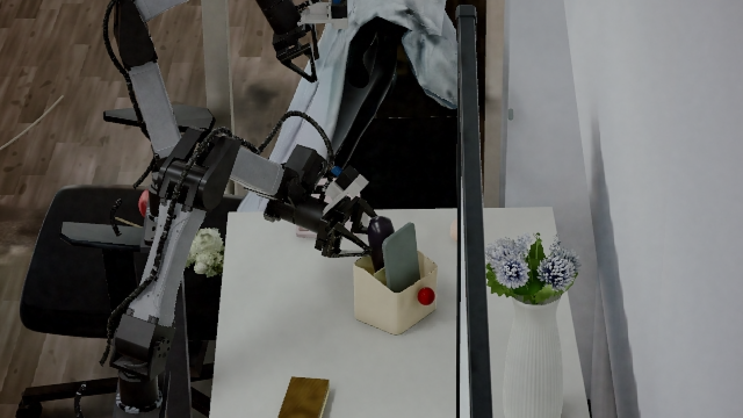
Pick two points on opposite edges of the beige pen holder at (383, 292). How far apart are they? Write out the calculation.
True size ~ 14.1 cm
Opposite edges: (354, 294), (436, 291)
Apparent size = sqrt((436 - 354)**2 + (294 - 291)**2) = 82 px
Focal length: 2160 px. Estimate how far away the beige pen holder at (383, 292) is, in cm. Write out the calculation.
Depth = focal length * true size / apparent size = 2160 * 14.1 / 82 = 371.4 cm
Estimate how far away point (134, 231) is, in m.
4.217
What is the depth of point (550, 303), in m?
3.309
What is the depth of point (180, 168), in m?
3.444
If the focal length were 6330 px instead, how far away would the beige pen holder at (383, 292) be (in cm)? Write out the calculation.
Depth = focal length * true size / apparent size = 6330 * 14.1 / 82 = 1088.5 cm
